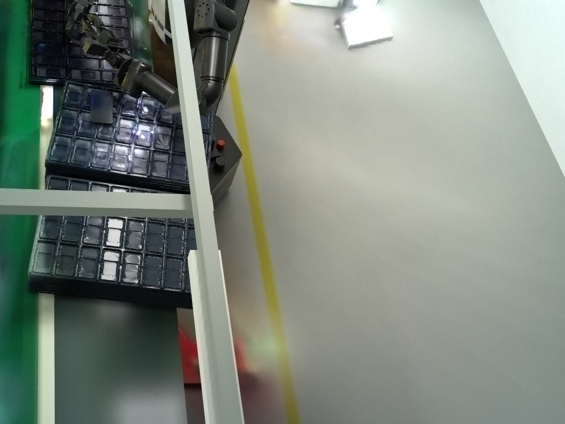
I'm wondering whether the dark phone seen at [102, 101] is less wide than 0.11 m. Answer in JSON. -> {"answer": true}
